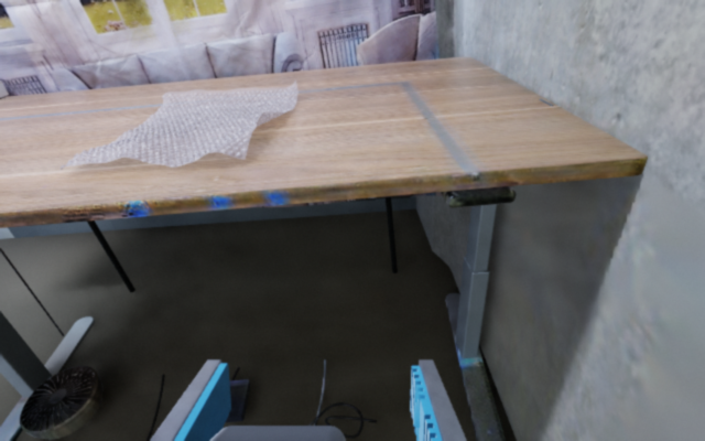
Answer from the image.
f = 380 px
Estimate depth: the bubble wrap sheet at (182, 122). 72 centimetres
Along the viewing direction, how far away is the spot at (46, 96)? 105 centimetres
Which one is farther, camera-wise: the spot at (538, 330) or the spot at (560, 95)? The spot at (538, 330)
How far from the camera would you say the spot at (457, 7) is? 113 centimetres
